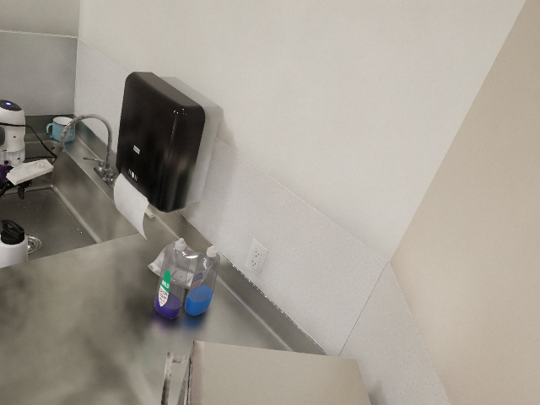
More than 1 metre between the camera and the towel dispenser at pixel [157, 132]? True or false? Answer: True.
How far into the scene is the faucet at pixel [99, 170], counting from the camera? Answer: I'd say 1.89 metres.
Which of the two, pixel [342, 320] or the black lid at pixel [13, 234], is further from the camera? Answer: Probably the black lid at pixel [13, 234].
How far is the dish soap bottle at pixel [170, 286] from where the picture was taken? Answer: It's about 1.26 metres away.
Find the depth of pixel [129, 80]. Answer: I'd estimate 1.37 metres.
